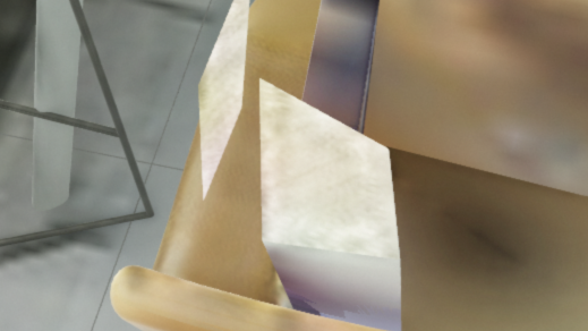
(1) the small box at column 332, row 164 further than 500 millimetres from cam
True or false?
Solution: True.
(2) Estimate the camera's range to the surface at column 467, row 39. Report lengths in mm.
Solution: Somewhere near 960 millimetres.
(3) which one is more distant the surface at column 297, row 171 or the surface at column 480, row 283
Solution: Looks like the surface at column 480, row 283.
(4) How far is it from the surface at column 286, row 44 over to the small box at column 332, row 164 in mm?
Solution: I get 388 millimetres.
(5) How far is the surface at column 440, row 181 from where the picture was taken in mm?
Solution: Approximately 1104 millimetres.
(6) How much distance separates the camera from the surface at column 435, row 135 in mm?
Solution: Approximately 1078 millimetres.
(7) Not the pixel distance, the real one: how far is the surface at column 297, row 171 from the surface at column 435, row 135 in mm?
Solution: 299 millimetres
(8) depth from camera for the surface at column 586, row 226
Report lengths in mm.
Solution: Roughly 1068 millimetres from the viewpoint.
